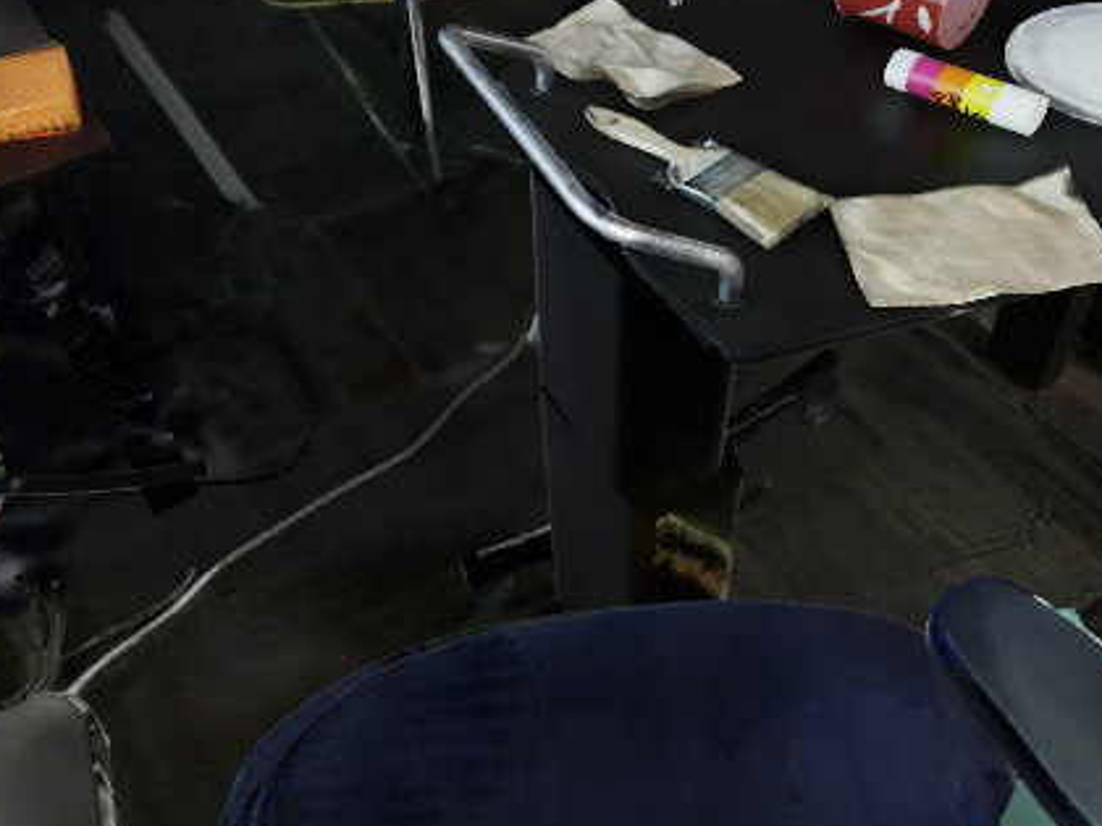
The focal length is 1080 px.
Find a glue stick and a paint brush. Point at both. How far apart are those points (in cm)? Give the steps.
Glue stick: pixel (966, 90), depth ≈ 80.8 cm
Paint brush: pixel (738, 200), depth ≈ 74.3 cm
Difference across the image ≈ 20.5 cm
Depth difference = 80.8 - 74.3 = 6.5 cm
Distance = √(difference across the image² + depth difference²) = √(20.5² + 6.5²) = 21.5 cm
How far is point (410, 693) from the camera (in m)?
0.718
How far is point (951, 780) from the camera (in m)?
0.656
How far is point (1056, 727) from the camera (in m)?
0.559
